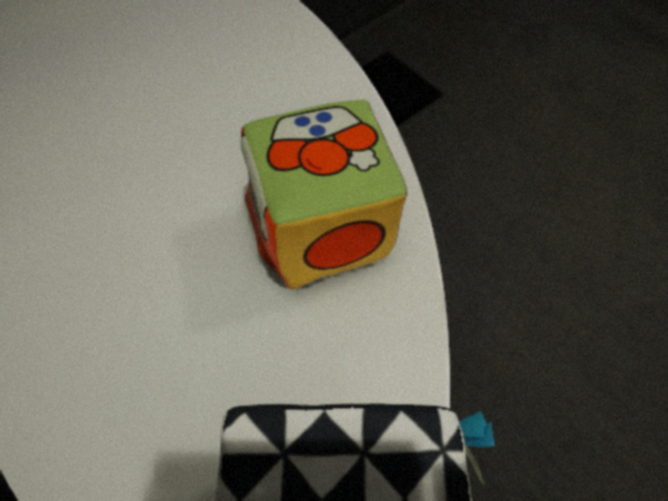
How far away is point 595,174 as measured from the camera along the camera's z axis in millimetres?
1276

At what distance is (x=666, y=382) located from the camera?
40.09 inches

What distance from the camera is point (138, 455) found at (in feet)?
0.889

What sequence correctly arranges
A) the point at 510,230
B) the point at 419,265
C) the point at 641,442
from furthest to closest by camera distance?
the point at 510,230 > the point at 641,442 > the point at 419,265

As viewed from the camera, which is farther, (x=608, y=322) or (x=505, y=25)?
(x=505, y=25)

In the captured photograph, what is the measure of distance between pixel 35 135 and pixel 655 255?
1.274m

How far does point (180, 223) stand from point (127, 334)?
0.084m

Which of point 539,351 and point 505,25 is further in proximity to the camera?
point 505,25

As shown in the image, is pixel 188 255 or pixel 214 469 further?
pixel 188 255

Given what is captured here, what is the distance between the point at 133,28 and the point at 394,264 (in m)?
0.329

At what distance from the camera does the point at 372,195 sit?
0.845ft

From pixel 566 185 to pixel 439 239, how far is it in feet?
1.253

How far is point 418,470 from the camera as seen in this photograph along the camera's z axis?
0.488 feet

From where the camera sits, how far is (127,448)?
0.273 metres

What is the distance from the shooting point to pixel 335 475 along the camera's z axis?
0.148 metres

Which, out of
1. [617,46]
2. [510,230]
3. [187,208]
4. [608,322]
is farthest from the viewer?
[617,46]

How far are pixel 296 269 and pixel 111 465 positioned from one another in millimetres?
149

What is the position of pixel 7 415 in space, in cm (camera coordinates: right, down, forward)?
(-18.9, 9.5, 28.1)

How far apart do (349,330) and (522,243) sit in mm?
980

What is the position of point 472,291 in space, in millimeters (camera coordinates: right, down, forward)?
(318, 94, 1115)

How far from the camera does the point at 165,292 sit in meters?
0.318

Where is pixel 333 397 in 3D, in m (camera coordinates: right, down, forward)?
(0.000, 0.086, 0.286)

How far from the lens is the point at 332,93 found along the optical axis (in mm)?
404
